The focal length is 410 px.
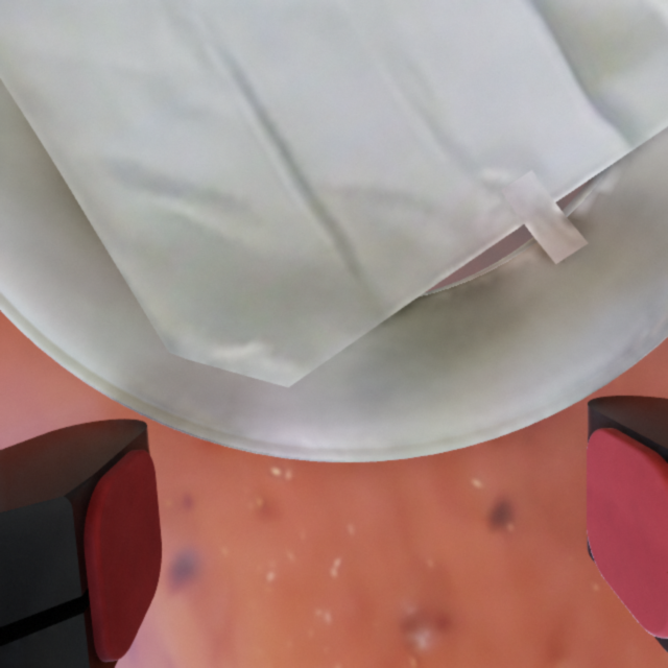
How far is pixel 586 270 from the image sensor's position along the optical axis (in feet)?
0.324

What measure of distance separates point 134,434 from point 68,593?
0.035 m

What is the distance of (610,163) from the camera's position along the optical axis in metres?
0.099

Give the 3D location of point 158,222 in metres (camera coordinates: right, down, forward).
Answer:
(-0.043, -0.027, 0.101)

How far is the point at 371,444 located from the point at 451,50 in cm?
9.9

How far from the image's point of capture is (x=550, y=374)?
0.100m

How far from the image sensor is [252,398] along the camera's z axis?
10.0 centimetres

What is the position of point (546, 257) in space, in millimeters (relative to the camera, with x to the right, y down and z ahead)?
(52, -19, 101)

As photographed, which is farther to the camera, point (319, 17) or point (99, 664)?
point (319, 17)

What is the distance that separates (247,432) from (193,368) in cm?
2.1

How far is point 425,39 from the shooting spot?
0.100 meters

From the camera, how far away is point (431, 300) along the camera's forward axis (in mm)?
102

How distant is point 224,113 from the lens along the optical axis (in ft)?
0.331

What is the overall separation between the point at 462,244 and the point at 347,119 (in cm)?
4.2

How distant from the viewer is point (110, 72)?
0.101m

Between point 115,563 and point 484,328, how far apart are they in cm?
9.1

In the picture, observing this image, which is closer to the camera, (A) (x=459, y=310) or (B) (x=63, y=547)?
(B) (x=63, y=547)

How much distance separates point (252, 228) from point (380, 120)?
1.62 inches

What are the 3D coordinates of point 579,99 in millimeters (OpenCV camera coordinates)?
(60, -57, 101)

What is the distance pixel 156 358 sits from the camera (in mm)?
100
